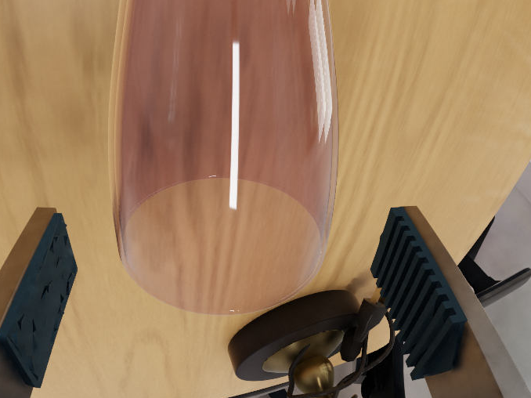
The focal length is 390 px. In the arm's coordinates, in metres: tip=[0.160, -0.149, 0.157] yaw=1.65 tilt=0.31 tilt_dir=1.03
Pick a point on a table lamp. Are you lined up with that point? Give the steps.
Table lamp: pixel (310, 332)
Where the gripper would land: (181, 114)
Offset right in the picture ~ 0.090 m
Offset up in the picture ~ -0.207 m
Picture right, in the arm's axes = (cos(yaw), sin(yaw)) = (cos(1.65), sin(1.65)) = (-0.079, 0.997)
Picture up, in the arm's axes = (-sin(yaw), cos(yaw)) = (-0.997, -0.079)
Move = offset right * picture right + offset up * picture up = 0.090 * (-0.079, 0.997) + (-0.207) * (-0.997, -0.079) = (0.199, 0.106) m
Target = tip + move = (0.160, -0.149) + (0.199, 0.106) = (0.359, -0.043) m
Length of the move = sqrt(0.199**2 + 0.106**2) = 0.225 m
Lined up (within 0.02 m)? 0.225 >= 0.02, so no
